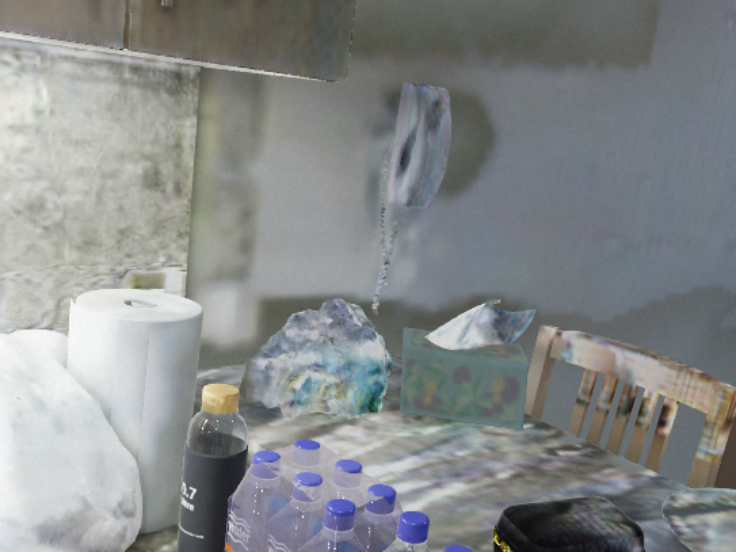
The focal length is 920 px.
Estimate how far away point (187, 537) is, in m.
1.101
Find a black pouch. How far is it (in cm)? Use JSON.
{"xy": [590, 537], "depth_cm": 92.9}
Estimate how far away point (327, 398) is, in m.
1.253
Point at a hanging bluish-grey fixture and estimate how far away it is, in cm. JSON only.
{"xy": [419, 183], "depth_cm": 156.0}
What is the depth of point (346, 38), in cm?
105.0
